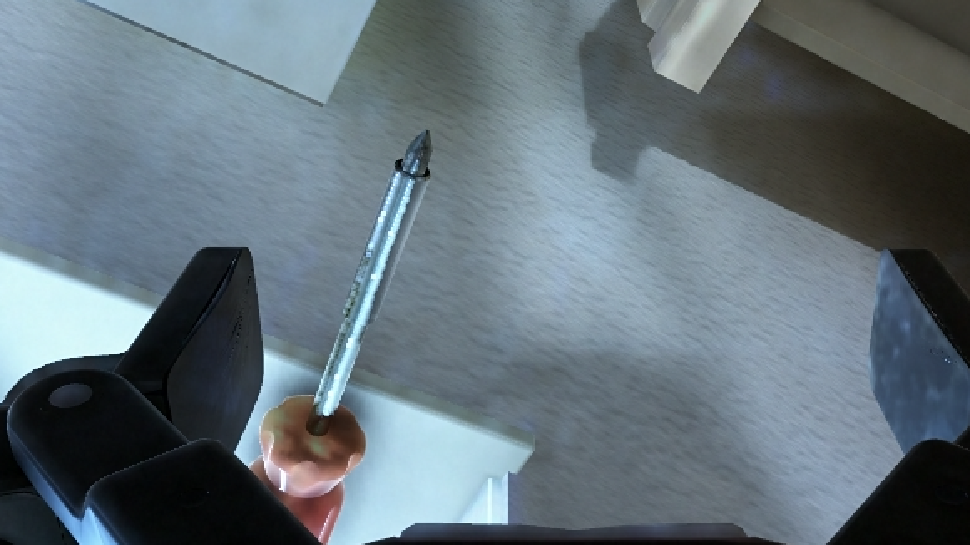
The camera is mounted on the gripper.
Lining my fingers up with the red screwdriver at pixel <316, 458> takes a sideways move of 6.7 cm left.
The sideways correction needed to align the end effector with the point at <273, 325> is 8.9 cm left.
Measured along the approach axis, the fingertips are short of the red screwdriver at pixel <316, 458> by 10.8 cm.
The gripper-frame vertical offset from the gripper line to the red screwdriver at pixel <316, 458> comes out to 10.8 cm down.
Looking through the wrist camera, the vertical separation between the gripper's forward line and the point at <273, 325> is 9.4 cm down.
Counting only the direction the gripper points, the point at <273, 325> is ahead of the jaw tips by 15.9 cm.
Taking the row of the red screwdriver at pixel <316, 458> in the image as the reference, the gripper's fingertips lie above it.
